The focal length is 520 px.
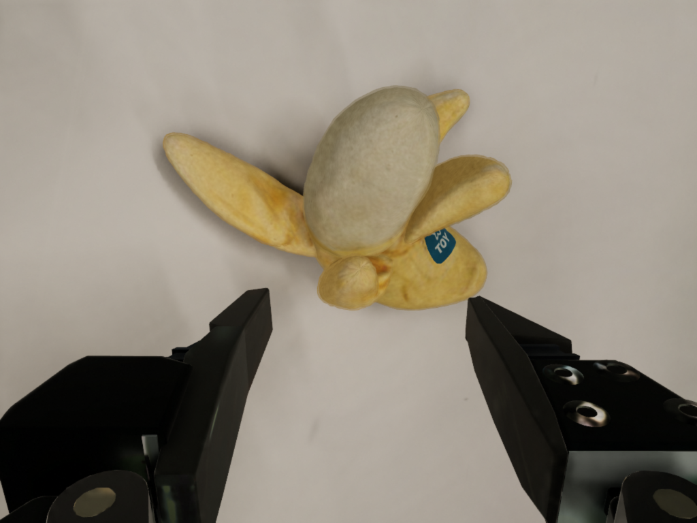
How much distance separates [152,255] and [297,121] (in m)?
0.07

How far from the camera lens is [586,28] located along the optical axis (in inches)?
9.69

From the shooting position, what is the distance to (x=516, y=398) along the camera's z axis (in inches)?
3.47

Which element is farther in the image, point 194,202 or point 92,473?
point 194,202

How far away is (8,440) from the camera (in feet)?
0.24

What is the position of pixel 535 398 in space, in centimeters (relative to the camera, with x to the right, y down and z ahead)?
(3.0, 2.2, 8.5)

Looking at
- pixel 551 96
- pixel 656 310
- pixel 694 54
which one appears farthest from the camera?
pixel 656 310

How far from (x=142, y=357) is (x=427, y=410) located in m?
0.21

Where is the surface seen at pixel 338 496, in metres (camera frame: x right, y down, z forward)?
(-0.005, 0.121, 0.270)

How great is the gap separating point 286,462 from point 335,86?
0.565 feet

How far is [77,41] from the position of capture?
16.6 centimetres

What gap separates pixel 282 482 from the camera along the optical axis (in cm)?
25.2

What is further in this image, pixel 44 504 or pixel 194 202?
pixel 194 202

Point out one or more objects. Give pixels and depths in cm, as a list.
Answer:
- plush banana (378, 155): 14.8 cm

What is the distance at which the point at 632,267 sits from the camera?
0.31 metres

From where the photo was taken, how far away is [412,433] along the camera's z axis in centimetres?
27.8

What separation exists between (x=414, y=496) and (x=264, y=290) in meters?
0.21

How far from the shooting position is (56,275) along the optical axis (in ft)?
0.60
